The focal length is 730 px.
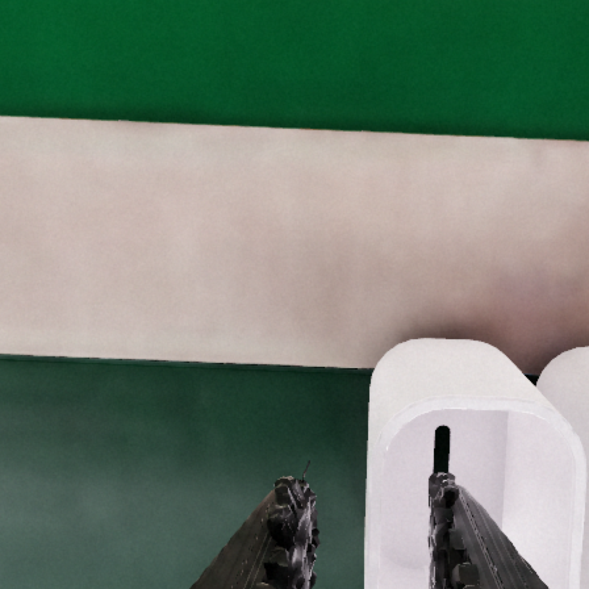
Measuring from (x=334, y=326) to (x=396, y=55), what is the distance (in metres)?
0.050

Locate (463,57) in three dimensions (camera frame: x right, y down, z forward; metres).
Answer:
(0.030, -0.043, 0.130)

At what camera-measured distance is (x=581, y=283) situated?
126mm

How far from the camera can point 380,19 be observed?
13.1 cm

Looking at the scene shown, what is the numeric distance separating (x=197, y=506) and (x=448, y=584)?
70mm

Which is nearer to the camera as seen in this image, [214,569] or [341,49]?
[214,569]

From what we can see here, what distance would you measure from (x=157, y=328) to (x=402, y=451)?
0.161 feet

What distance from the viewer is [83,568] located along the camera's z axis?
0.141 meters

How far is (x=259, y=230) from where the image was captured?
13.1cm

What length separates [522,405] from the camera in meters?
0.087

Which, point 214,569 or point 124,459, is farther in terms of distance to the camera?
point 124,459

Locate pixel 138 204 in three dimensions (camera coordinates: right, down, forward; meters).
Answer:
(-0.027, -0.016, 0.133)

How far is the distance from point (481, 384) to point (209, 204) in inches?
2.39

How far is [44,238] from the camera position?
0.135m

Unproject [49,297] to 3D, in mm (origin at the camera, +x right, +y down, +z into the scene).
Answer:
(-43, 1, 136)

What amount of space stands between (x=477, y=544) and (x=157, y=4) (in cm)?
10.8

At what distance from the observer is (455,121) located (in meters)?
0.131

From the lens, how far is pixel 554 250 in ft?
0.413

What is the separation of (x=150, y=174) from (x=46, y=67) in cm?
2.8

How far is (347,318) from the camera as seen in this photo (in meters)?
0.131
